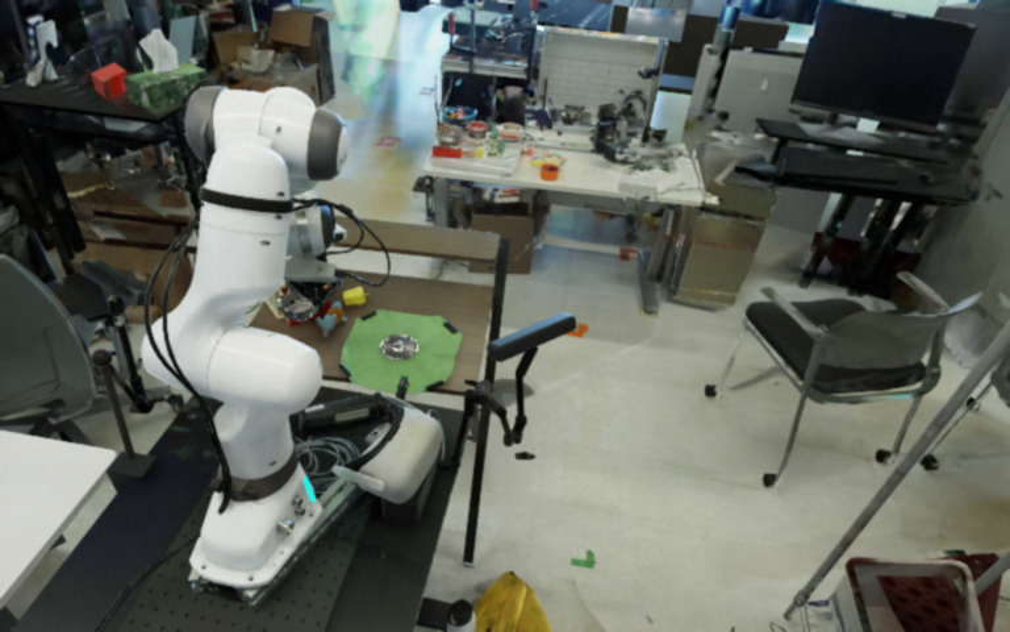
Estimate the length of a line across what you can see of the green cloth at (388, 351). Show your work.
Physical size ≈ 29.0 cm
Edge pixels: (344, 346), (454, 359)
Size in the image = √((454 − 344)² + (359 − 346)²) = 111 px
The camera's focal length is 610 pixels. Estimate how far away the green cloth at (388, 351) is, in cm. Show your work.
Distance = focal length × physical size / size in the image = 610 × 29.0 / 111 = 159.4 cm
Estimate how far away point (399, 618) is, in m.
0.99
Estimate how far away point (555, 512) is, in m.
2.05
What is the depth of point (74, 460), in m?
1.23
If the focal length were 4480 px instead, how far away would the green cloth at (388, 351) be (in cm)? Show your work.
Distance = focal length × physical size / size in the image = 4480 × 29.0 / 111 = 1170.5 cm
